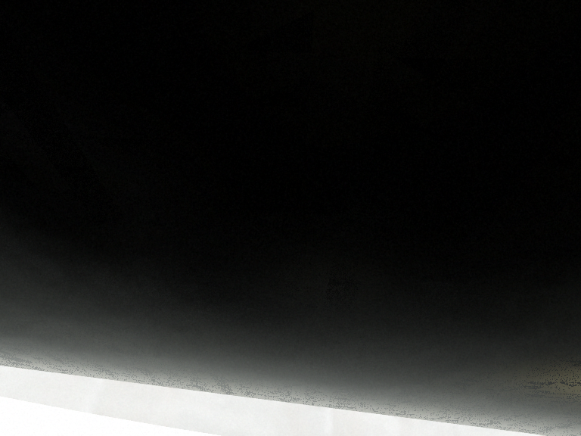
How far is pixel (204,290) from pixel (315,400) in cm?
about 37.6 cm
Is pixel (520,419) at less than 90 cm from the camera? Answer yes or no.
yes
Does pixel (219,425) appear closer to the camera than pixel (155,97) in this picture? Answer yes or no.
no
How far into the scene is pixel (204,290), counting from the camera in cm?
about 22.3 cm
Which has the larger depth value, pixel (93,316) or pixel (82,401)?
pixel (82,401)
